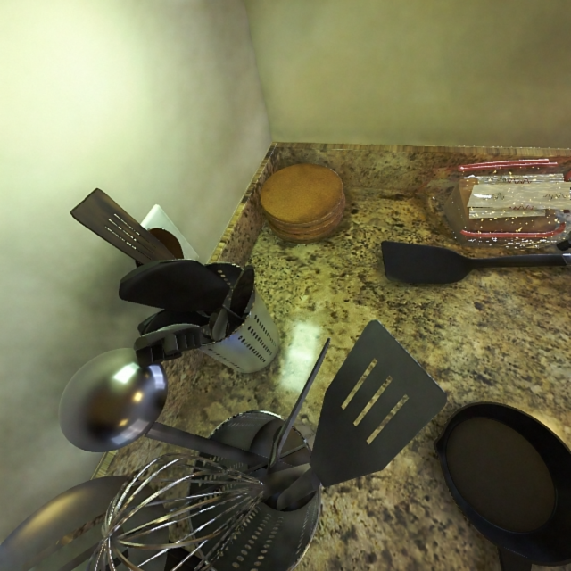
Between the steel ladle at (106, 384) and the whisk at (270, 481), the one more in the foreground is the steel ladle.
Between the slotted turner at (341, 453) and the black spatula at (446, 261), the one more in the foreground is the slotted turner.
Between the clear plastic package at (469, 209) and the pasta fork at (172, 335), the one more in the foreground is the pasta fork.
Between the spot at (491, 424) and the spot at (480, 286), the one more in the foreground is the spot at (491, 424).
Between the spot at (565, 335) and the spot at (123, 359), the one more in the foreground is the spot at (123, 359).
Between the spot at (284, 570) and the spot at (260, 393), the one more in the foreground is the spot at (284, 570).
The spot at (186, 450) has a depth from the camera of 15 in.
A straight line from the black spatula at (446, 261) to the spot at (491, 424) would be 11 in long.
